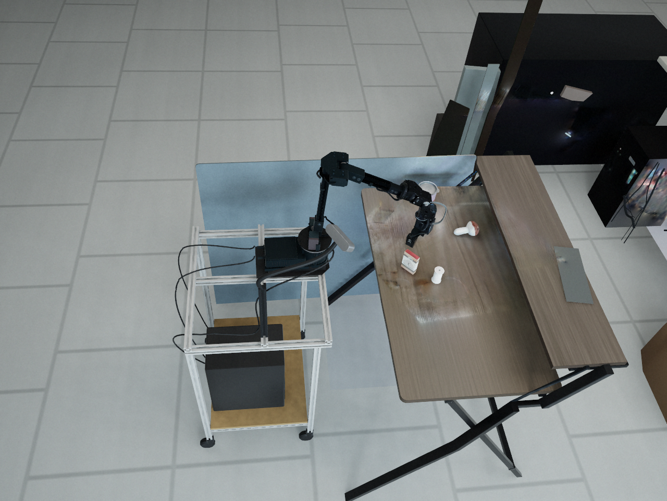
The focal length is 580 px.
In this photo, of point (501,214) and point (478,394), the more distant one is point (501,214).
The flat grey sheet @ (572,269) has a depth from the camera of 5.4 ft.
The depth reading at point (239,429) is 6.6 ft.
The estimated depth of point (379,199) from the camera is 6.5 ft.
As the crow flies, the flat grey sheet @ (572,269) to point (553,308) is 0.5 ft.
